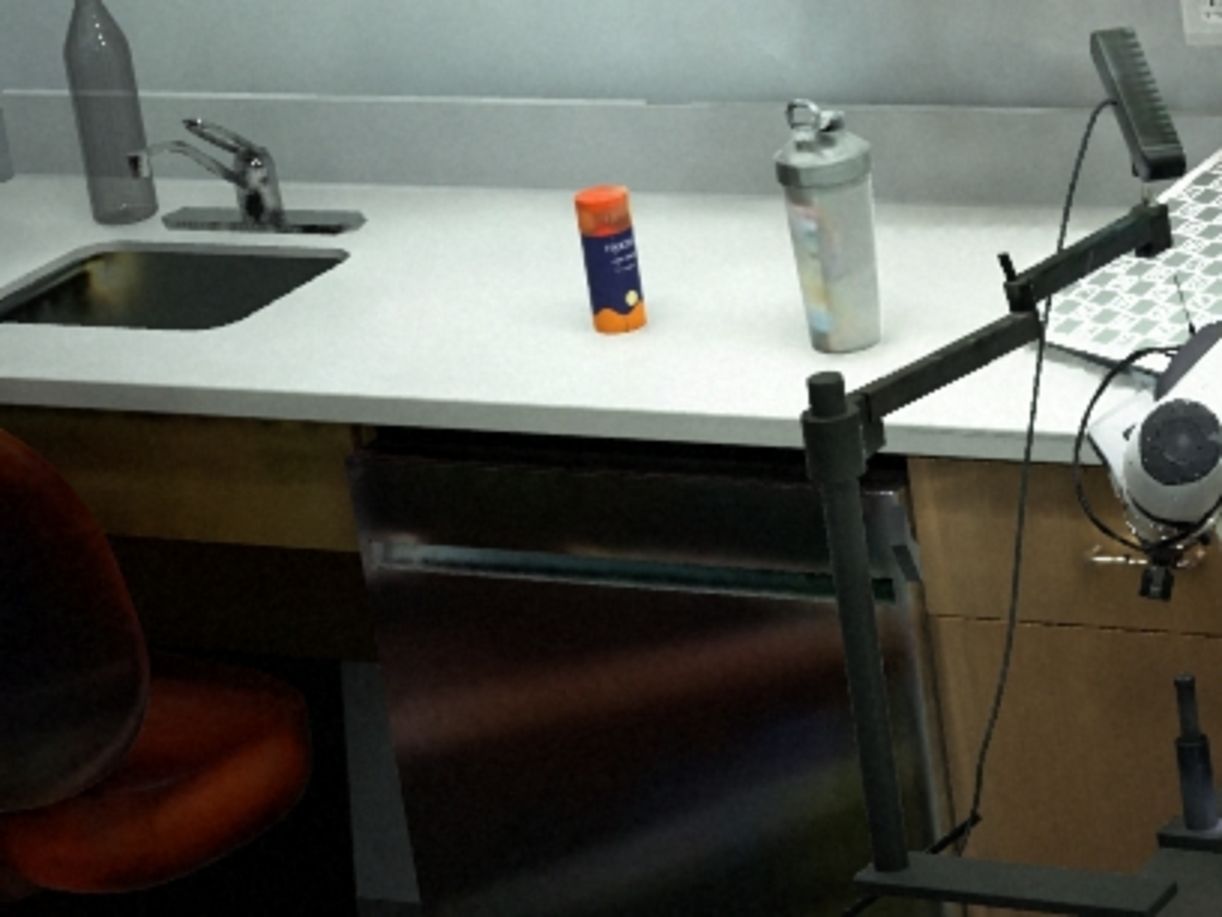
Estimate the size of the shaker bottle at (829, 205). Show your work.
Actual size ~ 24.0 cm
Edges: (815, 105), (850, 353)
Apparent size = sqrt((850 - 815)**2 + (353 - 105)**2) = 250 px
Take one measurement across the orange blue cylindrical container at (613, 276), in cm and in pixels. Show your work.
Actual size ~ 14.2 cm
Edges: (599, 186), (622, 332)
Apparent size = sqrt((622 - 599)**2 + (332 - 186)**2) = 148 px
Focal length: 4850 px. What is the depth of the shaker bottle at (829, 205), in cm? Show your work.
Distance from the camera = focal length * actual size / apparent size = 4850 * 24.0 / 250 = 465.6 cm
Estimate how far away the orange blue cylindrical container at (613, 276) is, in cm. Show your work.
Distance from the camera = focal length * actual size / apparent size = 4850 * 14.2 / 148 = 465.3 cm
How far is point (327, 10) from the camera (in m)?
5.255
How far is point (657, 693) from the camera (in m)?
4.540
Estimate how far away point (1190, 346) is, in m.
3.955
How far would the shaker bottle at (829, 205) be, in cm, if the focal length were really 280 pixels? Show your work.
Distance from the camera = focal length * actual size / apparent size = 280 * 24.0 / 250 = 26.9 cm
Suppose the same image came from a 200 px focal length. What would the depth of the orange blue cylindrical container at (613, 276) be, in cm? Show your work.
Distance from the camera = focal length * actual size / apparent size = 200 * 14.2 / 148 = 19.2 cm
